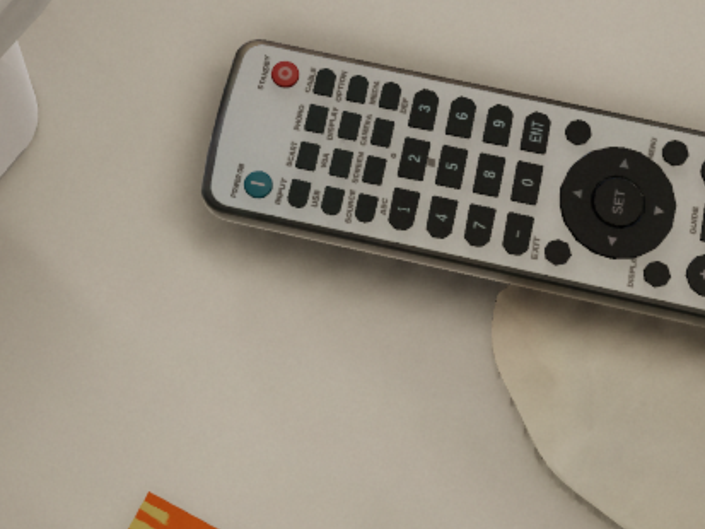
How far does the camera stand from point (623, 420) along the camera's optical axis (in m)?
0.283

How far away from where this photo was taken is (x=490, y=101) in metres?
0.273

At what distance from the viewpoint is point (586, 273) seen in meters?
0.263

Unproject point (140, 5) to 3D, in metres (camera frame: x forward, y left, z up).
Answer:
(0.292, 0.060, 0.074)

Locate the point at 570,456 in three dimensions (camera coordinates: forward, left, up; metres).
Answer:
(0.280, -0.058, -0.052)

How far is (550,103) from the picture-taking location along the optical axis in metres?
0.274

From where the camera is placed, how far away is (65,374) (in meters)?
0.280

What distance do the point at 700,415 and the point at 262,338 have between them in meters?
0.121

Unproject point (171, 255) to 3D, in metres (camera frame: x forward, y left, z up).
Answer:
(0.285, 0.050, 0.003)

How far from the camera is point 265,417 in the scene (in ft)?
0.921

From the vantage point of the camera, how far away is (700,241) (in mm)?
267

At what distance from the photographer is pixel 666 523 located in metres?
0.278

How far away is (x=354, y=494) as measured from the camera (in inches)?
11.00
